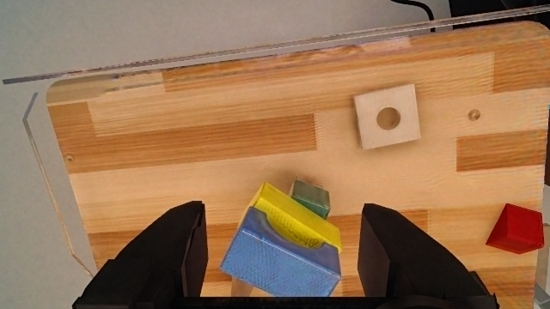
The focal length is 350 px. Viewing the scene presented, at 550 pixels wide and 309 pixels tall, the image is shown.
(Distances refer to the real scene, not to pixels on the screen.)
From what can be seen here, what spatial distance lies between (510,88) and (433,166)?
78 millimetres

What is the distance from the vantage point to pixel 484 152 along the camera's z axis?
0.274 metres

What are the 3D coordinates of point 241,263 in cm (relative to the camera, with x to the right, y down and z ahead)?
(-1.8, 5.9, 19.1)

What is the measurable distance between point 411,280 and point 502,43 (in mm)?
242

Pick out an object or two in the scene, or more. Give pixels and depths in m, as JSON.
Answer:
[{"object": "square wooden block", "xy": [368, 112], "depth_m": 0.263}, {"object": "blue arch block", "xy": [261, 251], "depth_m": 0.187}, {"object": "red triangular block", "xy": [516, 234], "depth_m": 0.271}, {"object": "green block", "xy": [321, 197], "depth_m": 0.250}]

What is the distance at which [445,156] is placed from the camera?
278 mm

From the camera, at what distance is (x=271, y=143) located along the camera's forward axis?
0.947 feet

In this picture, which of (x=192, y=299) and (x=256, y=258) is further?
(x=256, y=258)

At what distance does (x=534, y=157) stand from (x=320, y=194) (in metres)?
0.170

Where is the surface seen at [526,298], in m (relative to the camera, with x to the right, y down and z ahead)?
(0.217, 0.125, 0.305)

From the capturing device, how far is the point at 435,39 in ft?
0.836

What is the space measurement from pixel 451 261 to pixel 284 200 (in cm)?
14.8

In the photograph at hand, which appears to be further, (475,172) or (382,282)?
(475,172)

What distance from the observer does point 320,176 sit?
0.960ft

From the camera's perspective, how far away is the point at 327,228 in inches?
9.06

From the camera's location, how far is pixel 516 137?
0.268 m

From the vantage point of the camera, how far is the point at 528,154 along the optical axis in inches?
10.67

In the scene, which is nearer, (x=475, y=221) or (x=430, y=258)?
(x=430, y=258)
